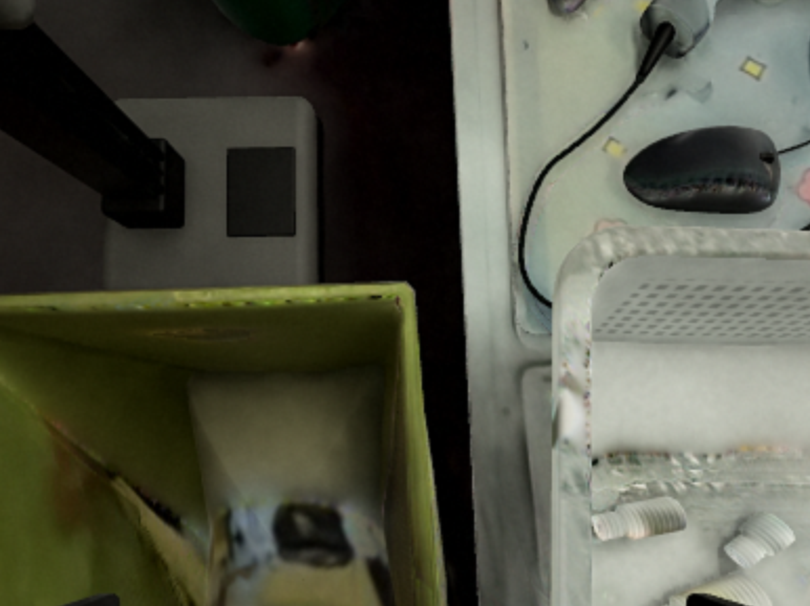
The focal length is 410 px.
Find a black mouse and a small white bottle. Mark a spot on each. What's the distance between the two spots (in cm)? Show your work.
Black mouse: pixel (722, 168), depth ≈ 29.1 cm
Small white bottle: pixel (636, 527), depth ≈ 28.3 cm
Gap across the image ≈ 26.3 cm
Depth gap = 29.1 − 28.3 = 0.8 cm
Distance = √(gap across the image² + depth gap²) = √(26.3² + 0.8²) = 26.3 cm
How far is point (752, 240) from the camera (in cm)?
21.5
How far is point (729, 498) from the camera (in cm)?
30.7
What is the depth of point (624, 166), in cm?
32.6
